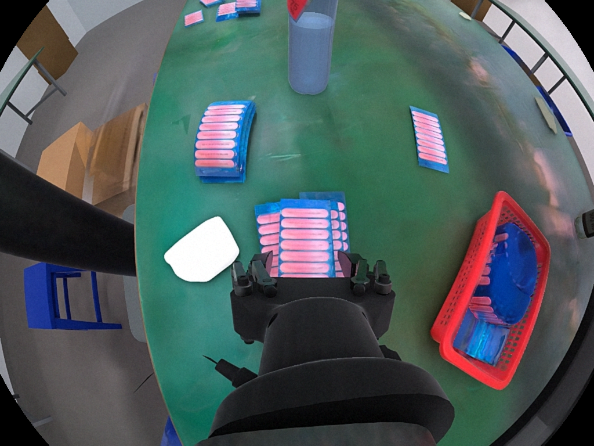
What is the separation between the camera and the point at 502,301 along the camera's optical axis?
0.593ft

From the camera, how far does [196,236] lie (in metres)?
0.246

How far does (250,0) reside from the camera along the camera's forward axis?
370mm

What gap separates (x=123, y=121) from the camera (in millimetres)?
949

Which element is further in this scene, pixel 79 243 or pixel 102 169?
pixel 102 169

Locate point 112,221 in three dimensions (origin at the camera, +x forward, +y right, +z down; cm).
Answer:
(35.5, -36.7, -0.3)

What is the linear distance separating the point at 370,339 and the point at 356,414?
3.9 centimetres

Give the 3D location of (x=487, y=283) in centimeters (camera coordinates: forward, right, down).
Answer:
(19.4, 22.0, 6.9)

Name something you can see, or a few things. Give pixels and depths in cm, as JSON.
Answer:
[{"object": "red plastic basket", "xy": [442, 333], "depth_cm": 19.7}, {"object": "translucent bottle", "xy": [314, 46], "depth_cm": 22.5}]

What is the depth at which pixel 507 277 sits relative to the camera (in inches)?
7.33

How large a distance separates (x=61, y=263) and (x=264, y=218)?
14.32 inches

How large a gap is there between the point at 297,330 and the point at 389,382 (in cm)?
4.1

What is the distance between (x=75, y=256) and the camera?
0.827ft

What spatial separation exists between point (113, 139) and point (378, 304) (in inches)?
55.78

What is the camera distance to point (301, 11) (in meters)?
0.178

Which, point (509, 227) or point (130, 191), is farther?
point (130, 191)

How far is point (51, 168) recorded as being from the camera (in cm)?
77.6

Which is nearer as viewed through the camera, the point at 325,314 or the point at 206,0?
the point at 325,314
